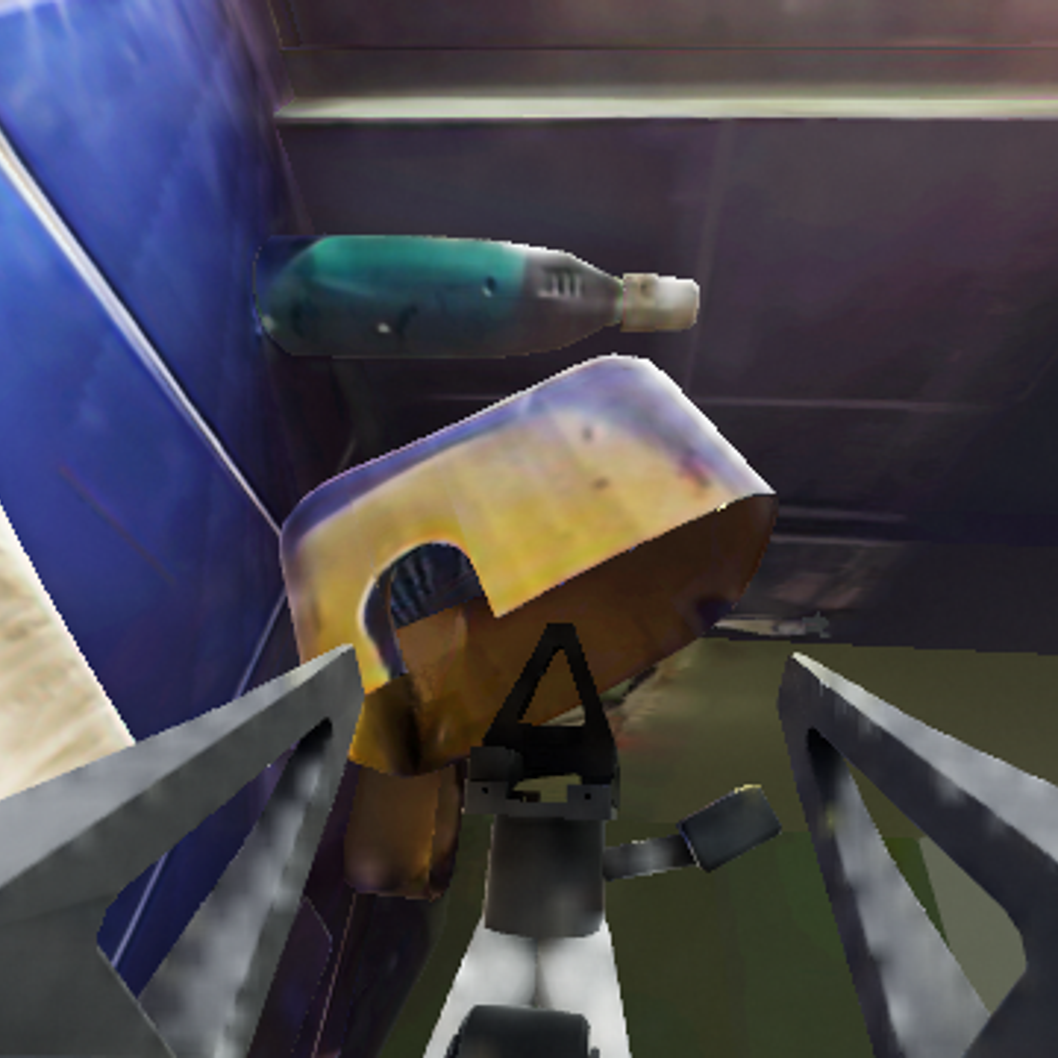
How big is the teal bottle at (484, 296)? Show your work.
Real span ~ 22.6 cm
Opposite edges: (256, 296), (622, 296)
Span in the image = 622 - 256 = 366 px
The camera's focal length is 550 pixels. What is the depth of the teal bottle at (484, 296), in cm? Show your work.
Depth = focal length * real span / span in the image = 550 * 22.6 / 366 = 34.0 cm
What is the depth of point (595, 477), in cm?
19.7
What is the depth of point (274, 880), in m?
0.088
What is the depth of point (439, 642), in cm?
32.9
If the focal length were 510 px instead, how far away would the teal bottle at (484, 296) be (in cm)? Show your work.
Depth = focal length * real span / span in the image = 510 * 22.6 / 366 = 31.5 cm
